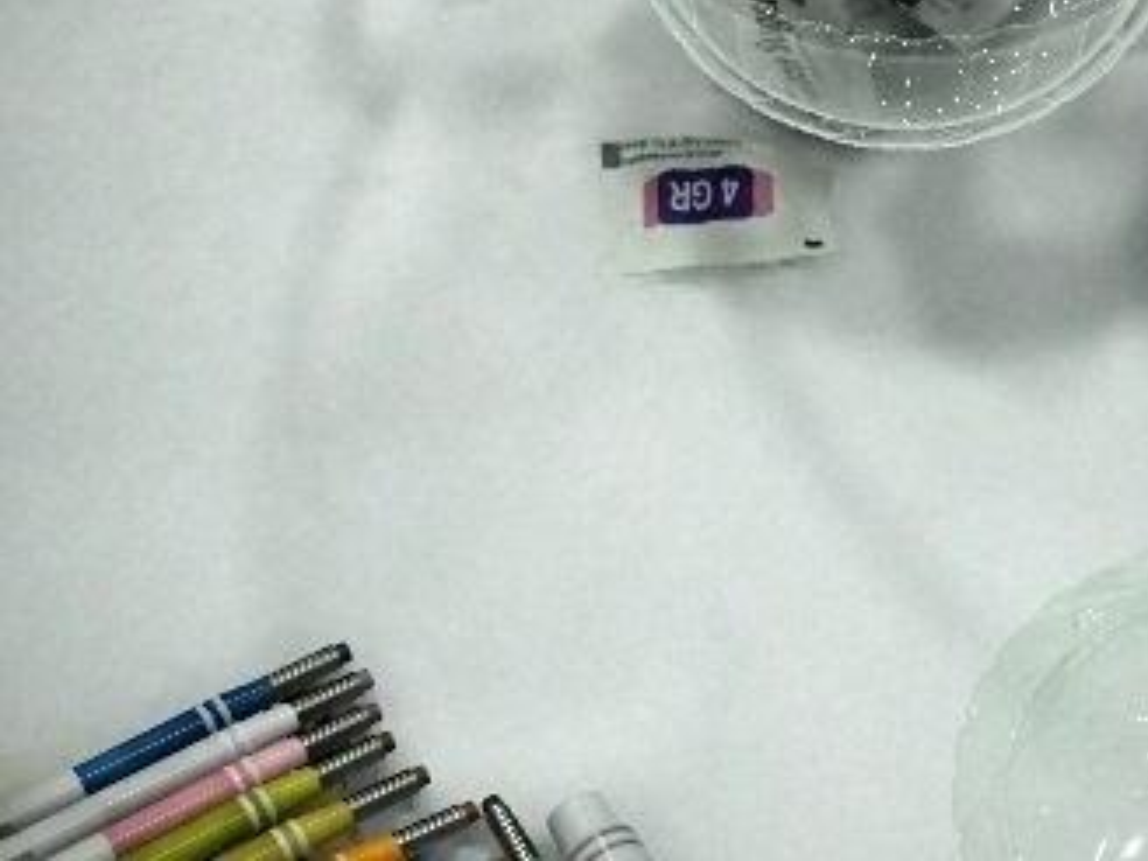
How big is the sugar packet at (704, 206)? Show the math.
Physical span ≈ 4.6 cm
Edge pixels: (602, 206), (829, 206)
Apparent span = 829 - 602 = 227 px
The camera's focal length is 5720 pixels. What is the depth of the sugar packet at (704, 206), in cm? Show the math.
Depth = focal length × physical span / apparent span = 5720 × 4.6 / 227 = 115.9 cm
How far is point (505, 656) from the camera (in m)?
1.086
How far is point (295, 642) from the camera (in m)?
1.086
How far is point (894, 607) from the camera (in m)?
1.097
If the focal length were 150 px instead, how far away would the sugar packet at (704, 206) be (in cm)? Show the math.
Depth = focal length × physical span / apparent span = 150 × 4.6 / 227 = 3.0 cm
